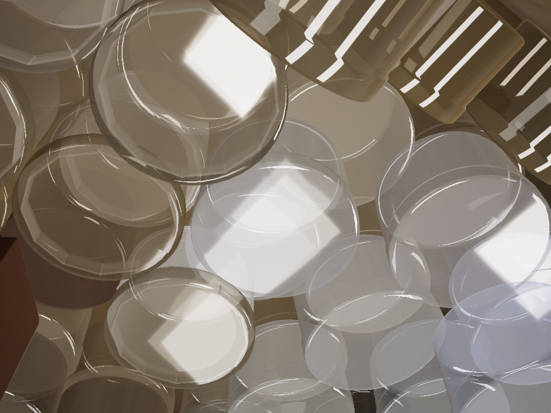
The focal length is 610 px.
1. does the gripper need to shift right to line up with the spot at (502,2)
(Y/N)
Y
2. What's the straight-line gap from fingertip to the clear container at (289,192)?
23.9 cm
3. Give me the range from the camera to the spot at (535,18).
29.7 cm
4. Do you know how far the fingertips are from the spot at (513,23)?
38.8 cm
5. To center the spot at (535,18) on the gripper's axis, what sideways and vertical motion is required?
12.4 cm right / 2.1 cm down
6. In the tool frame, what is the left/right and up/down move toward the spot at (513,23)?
15.7 cm right / 5.1 cm down
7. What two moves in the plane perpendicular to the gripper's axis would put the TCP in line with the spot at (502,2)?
14.7 cm right / 3.7 cm down
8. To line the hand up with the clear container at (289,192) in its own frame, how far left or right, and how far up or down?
0.4 cm right / 10.6 cm down
